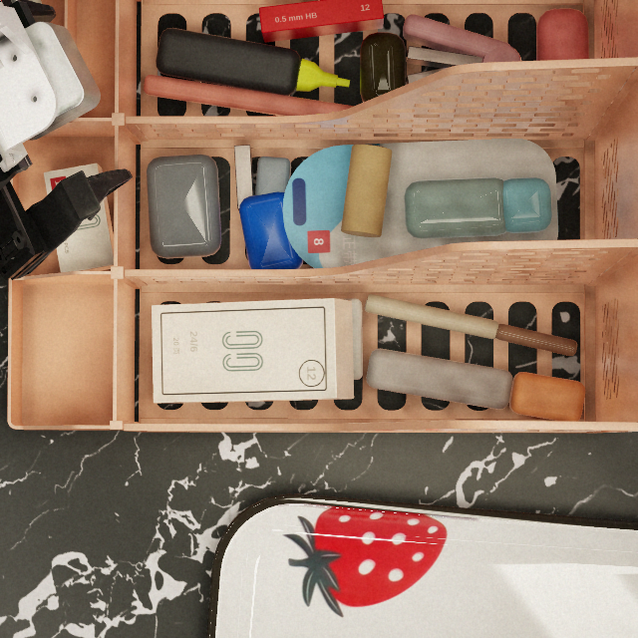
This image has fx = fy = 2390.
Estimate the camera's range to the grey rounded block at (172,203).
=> About 1.30 meters
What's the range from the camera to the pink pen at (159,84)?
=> About 1.31 meters
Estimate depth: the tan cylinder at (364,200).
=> About 1.27 meters
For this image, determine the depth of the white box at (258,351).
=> About 1.27 meters
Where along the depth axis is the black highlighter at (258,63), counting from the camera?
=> About 1.31 meters
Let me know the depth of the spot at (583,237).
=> About 1.32 meters
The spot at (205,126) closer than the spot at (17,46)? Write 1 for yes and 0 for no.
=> 0
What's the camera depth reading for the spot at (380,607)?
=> About 1.31 meters
